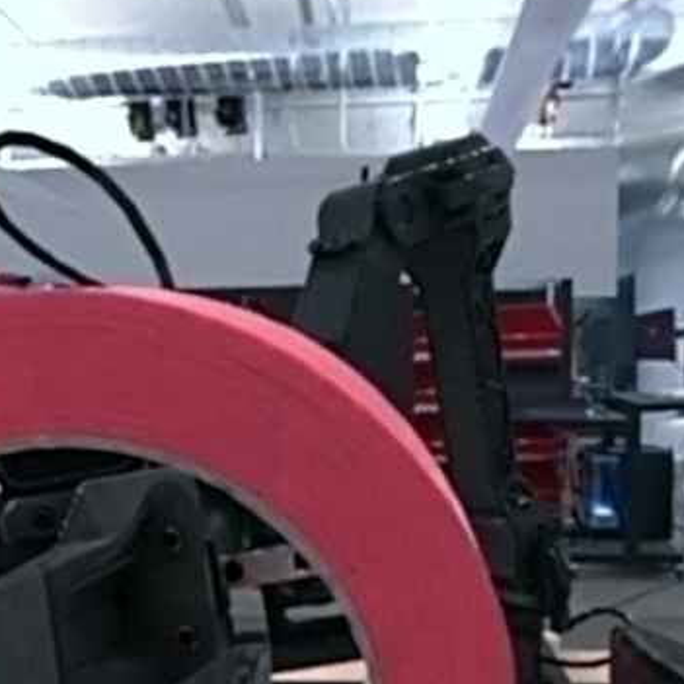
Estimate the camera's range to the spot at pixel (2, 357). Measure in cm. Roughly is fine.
9
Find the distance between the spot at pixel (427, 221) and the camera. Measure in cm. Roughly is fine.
40
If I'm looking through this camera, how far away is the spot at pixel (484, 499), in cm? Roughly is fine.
47
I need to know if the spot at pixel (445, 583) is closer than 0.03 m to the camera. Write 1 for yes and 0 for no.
0
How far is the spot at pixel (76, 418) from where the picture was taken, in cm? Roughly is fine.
9
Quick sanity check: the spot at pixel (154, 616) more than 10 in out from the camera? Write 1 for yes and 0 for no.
0
